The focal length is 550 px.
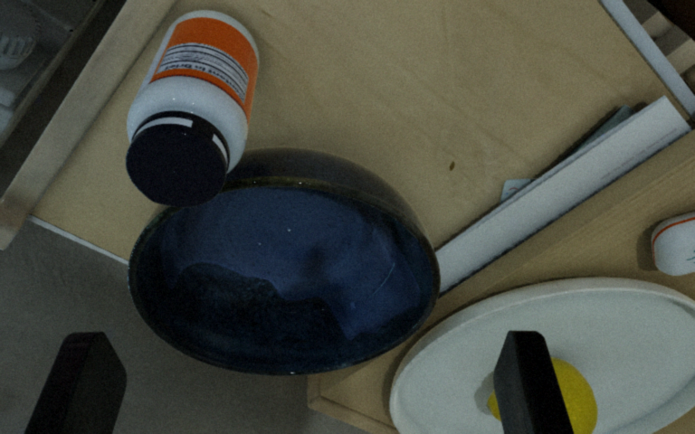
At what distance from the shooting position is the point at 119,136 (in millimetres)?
331

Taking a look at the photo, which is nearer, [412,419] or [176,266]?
[176,266]

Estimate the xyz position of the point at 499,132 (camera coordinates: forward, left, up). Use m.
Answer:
(0.341, -0.094, 0.052)

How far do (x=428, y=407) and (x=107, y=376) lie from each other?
0.40m

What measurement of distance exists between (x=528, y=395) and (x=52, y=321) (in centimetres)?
47.1

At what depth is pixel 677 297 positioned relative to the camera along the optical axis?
369 millimetres

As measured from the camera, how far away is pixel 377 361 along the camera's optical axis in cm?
44.1

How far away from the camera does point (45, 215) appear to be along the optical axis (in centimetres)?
37.0

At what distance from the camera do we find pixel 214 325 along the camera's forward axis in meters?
0.39

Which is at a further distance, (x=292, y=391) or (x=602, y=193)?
(x=292, y=391)

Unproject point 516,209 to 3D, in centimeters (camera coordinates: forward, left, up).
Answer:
(36.7, -11.2, 0.5)

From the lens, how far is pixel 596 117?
1.104ft

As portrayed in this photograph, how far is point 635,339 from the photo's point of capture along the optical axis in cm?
42.1

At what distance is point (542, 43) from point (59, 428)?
0.954ft

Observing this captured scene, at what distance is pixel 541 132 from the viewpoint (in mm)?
342

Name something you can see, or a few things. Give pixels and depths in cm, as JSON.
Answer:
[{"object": "pill bottle", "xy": [191, 150], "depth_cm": 21.3}, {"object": "dark blue bowl", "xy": [358, 263], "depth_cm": 39.8}]

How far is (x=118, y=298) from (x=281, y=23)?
1.164 feet

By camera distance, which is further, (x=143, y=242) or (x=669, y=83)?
(x=669, y=83)
